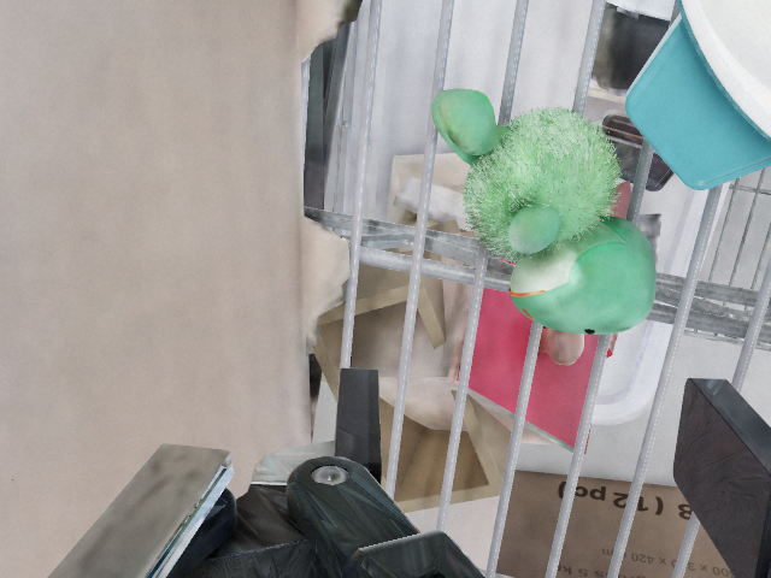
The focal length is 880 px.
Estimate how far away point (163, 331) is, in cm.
23.6
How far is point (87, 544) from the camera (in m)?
0.097
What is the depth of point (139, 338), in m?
0.230
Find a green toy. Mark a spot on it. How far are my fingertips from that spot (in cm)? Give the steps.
Where the fingertips would meet: pixel (525, 411), depth ≈ 17.1 cm
Green toy: pixel (539, 212), depth ≈ 21.8 cm
Ahead = object depth - fingertip depth = 21.8 - 17.1 = 4.7 cm
Right of the fingertips ≈ 1.1 cm
Down from the fingertips ≈ -4.3 cm
Straight-line distance = √(ahead² + right² + down²) = √(4.7² + 1.1² + (-4.3)²) = 6.5 cm
